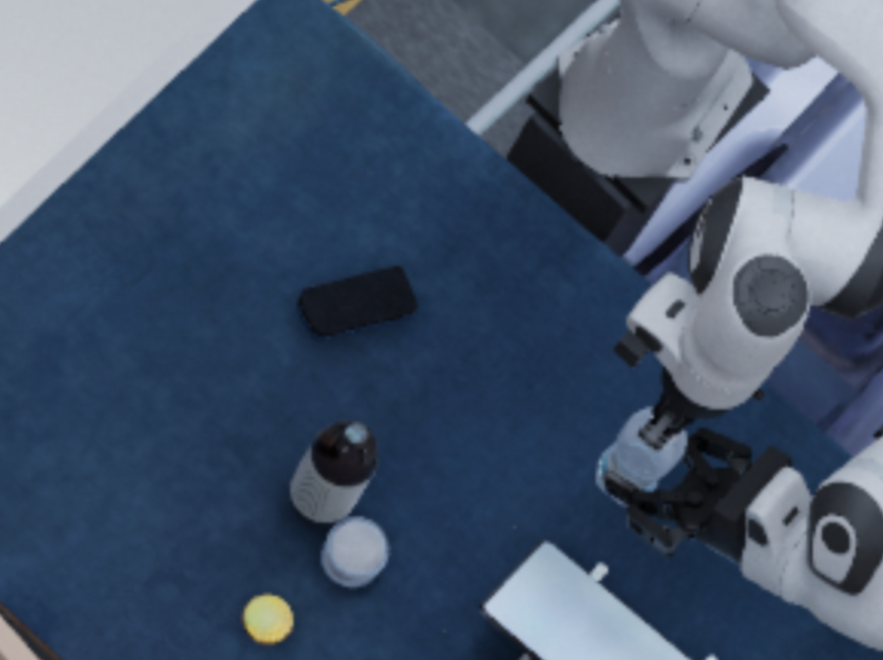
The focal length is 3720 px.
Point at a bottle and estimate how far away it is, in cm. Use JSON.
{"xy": [328, 496], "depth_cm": 355.2}
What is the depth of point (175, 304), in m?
3.68
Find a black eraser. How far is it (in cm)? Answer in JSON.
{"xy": [386, 285], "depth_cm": 372.3}
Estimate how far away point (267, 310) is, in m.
3.71
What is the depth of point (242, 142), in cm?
376.6
